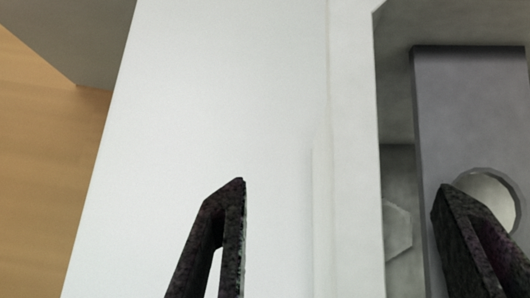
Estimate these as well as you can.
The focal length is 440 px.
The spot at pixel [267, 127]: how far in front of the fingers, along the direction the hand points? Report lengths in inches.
about 5 inches
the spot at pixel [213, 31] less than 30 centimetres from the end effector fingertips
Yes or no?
yes
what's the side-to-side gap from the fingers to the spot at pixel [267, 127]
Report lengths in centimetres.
left 2 centimetres
